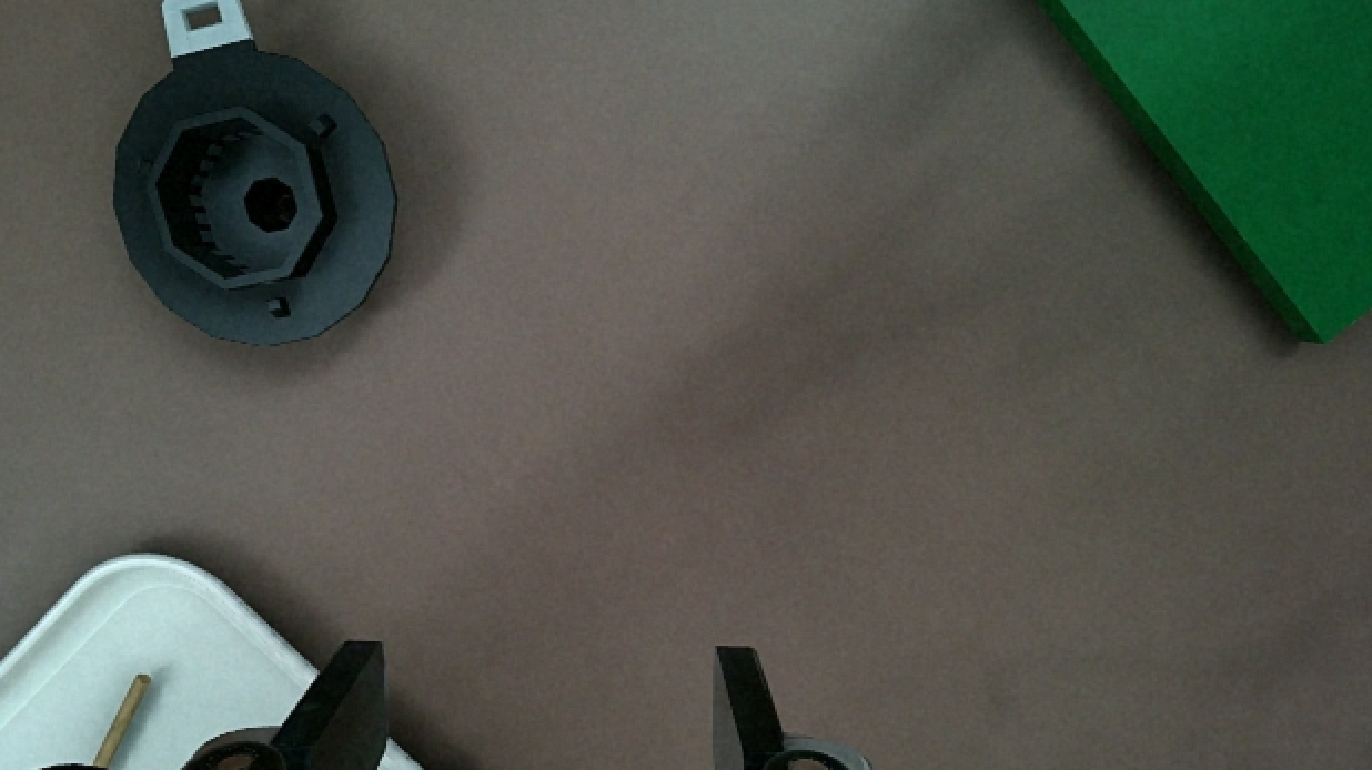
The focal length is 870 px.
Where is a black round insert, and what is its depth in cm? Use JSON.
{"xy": [207, 227], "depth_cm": 25.4}
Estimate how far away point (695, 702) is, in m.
0.298
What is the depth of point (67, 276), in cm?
27.9
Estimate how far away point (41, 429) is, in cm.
29.0
